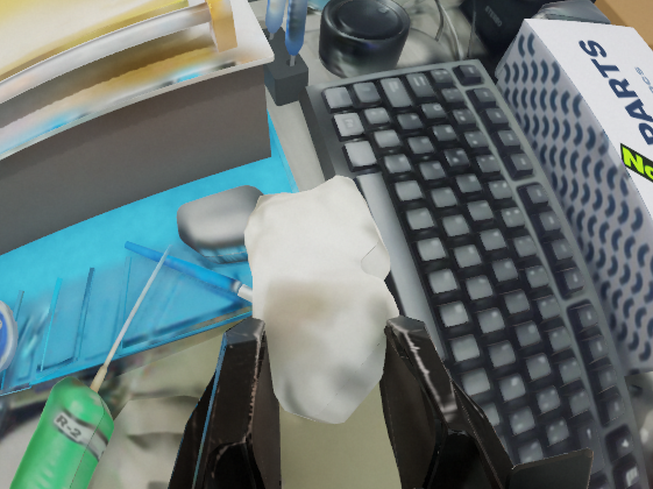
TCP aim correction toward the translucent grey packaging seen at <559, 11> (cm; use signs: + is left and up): [-18.2, 12.4]
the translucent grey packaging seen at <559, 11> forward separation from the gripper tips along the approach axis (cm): 19.0
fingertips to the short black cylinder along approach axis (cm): 21.7
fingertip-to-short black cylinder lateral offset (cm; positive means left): -5.0
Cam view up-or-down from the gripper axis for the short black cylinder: up
